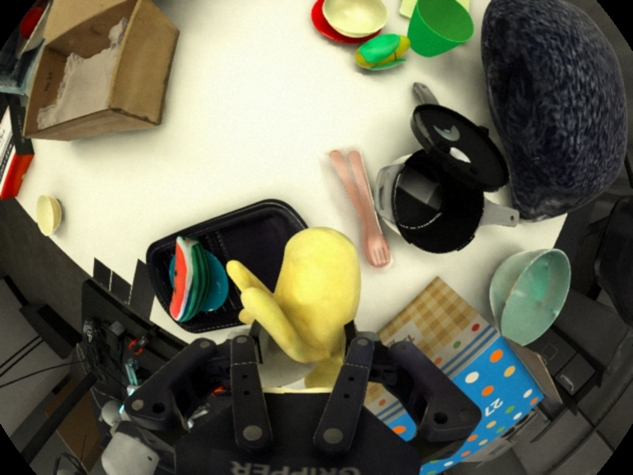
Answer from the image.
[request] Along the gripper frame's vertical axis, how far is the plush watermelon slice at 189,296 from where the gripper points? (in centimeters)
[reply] down by 5.5
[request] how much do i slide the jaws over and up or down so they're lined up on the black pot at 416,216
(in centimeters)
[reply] right by 14.2 and up by 3.7
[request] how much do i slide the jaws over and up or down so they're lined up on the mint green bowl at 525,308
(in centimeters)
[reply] right by 37.8 and down by 11.4
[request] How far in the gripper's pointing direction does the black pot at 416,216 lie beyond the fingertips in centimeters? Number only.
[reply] 17.4
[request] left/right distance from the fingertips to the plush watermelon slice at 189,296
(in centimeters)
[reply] left by 15.5
